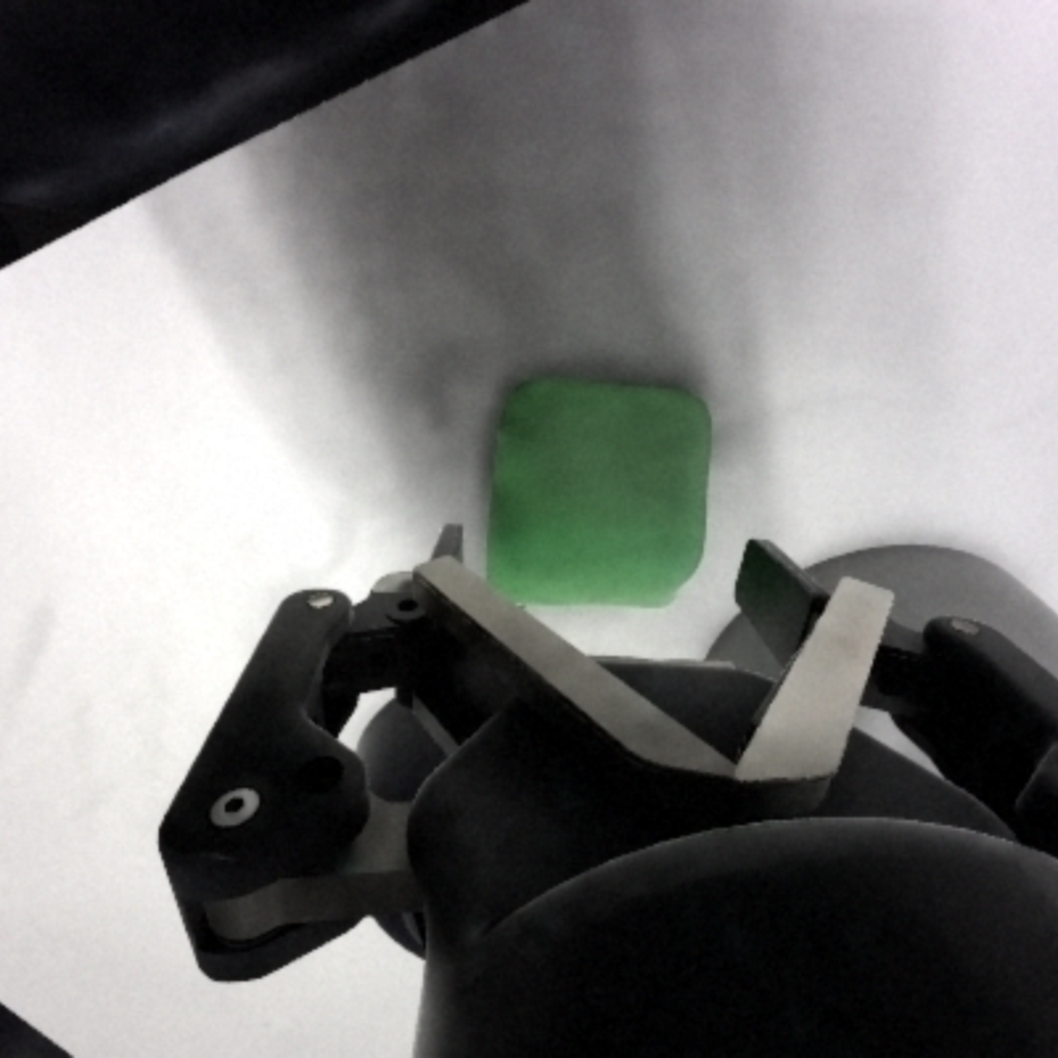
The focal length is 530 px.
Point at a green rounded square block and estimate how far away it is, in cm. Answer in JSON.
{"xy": [554, 535], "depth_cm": 17.6}
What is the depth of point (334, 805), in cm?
6.6
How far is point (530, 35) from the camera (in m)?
0.163
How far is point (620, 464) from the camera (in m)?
0.184
